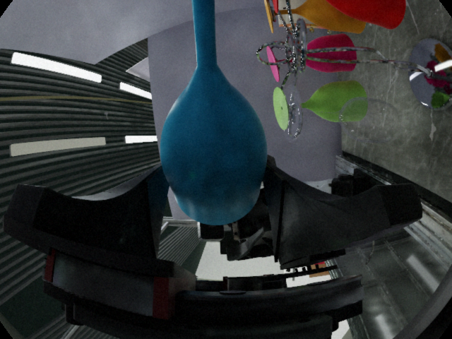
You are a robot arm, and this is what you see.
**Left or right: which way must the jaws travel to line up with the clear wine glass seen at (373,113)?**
Right.

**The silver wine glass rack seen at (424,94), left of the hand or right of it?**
Right.

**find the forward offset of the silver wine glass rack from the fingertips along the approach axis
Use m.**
0.151 m.

